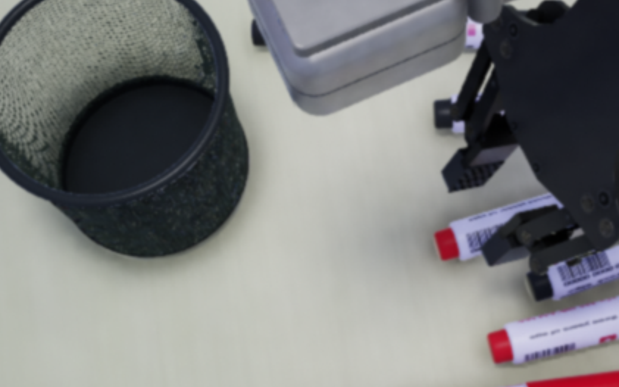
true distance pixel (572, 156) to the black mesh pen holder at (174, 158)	20.8 centimeters
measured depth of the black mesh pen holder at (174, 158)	47.9 centimeters
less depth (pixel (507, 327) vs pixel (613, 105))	Pixel (613, 105)
